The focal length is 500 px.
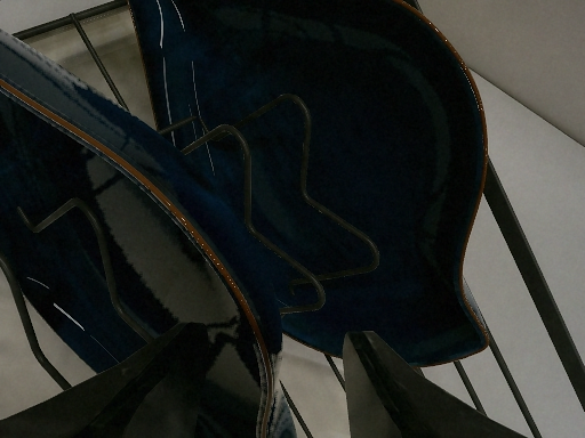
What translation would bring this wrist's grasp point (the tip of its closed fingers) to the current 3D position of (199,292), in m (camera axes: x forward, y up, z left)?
(0.036, 0.004, 0.028)

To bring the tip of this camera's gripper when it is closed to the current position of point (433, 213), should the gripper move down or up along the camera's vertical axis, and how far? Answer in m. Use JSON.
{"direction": "up", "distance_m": 0.032}

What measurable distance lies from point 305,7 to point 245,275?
122 mm

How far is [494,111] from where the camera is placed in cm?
41.8

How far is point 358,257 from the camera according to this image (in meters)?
0.239

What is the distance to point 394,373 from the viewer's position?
0.108 m

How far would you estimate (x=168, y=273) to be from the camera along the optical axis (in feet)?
0.608

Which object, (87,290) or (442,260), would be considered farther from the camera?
(87,290)

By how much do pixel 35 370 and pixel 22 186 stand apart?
10.3 cm

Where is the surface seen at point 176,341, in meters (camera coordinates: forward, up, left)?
(0.126, -0.031, 0.029)

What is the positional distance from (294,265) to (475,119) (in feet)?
0.280

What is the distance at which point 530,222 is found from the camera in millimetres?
427

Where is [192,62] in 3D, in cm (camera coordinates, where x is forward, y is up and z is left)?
(23.5, 7.3, 4.7)

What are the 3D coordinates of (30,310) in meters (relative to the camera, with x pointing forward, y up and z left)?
(0.253, -0.046, 0.132)

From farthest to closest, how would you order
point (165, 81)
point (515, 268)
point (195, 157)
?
point (515, 268), point (195, 157), point (165, 81)

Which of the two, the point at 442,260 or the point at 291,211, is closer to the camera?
the point at 442,260

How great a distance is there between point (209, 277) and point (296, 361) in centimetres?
16.5

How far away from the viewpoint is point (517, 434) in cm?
7.8

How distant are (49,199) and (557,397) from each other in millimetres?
420

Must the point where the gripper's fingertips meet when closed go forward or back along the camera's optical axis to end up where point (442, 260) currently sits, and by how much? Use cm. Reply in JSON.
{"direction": "forward", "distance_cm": 6.4}

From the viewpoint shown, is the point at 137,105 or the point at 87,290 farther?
the point at 137,105

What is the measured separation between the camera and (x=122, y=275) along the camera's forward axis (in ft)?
0.698

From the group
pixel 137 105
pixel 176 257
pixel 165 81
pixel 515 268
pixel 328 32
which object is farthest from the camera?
pixel 515 268

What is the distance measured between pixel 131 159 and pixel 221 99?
14.4 cm

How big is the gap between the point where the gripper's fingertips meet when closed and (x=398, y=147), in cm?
9.8

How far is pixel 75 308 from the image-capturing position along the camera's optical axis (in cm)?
23.6

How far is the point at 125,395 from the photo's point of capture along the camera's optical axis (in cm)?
9.0
